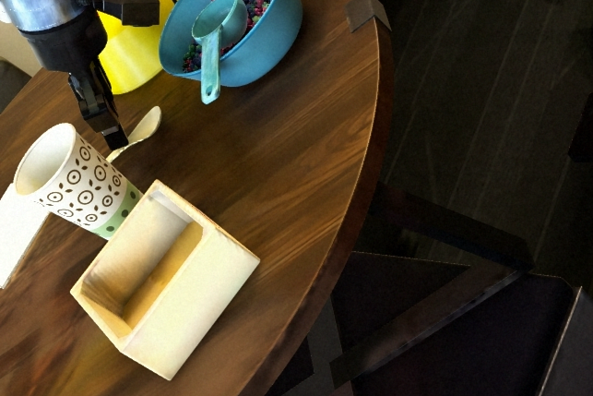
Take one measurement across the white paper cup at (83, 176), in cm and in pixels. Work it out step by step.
Physical size ≈ 7.3 cm
Edge pixels: (55, 213), (100, 154)
Size in the image = sqrt((100 - 55)^2 + (213 - 154)^2) = 74 px
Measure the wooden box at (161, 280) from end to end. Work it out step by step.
Physical size ≈ 13.4 cm
Edge pixels: (113, 344), (210, 218)
Size in the image = sqrt((210 - 113)^2 + (344 - 218)^2) = 159 px
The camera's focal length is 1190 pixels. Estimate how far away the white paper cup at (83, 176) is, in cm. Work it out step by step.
Distance = focal length * physical size / size in the image = 1190 * 7.3 / 74 = 117.4 cm
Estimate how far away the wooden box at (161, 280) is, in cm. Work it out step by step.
Distance = focal length * physical size / size in the image = 1190 * 13.4 / 159 = 100.3 cm
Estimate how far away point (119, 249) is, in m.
1.110
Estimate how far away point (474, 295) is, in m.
1.442
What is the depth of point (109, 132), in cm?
125.9
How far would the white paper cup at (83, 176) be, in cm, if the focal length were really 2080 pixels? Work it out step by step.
Distance = focal length * physical size / size in the image = 2080 * 7.3 / 74 = 205.2 cm
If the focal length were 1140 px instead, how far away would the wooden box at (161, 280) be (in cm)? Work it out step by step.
Distance = focal length * physical size / size in the image = 1140 * 13.4 / 159 = 96.1 cm
